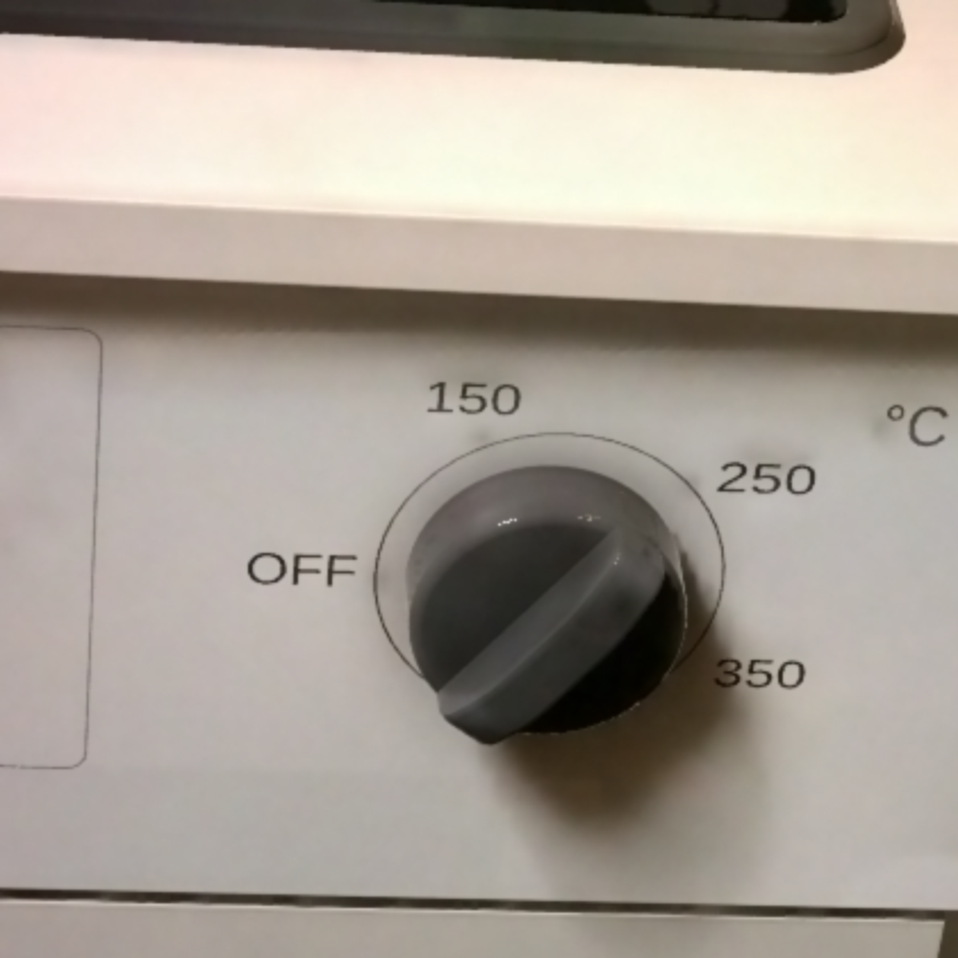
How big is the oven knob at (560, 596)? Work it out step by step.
True size: about 3.9 cm
Edges: (407, 622), (682, 577)
Apparent size = sqrt((682 - 407)^2 + (622 - 577)^2) = 279 px
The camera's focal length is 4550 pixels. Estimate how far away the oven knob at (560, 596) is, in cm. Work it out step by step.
Distance = focal length * true size / apparent size = 4550 * 3.9 / 279 = 63.6 cm
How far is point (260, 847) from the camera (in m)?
0.681
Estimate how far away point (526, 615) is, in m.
0.641
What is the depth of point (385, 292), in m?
0.623
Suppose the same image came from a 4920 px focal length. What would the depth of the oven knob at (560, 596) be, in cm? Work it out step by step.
Distance = focal length * true size / apparent size = 4920 * 3.9 / 279 = 68.8 cm
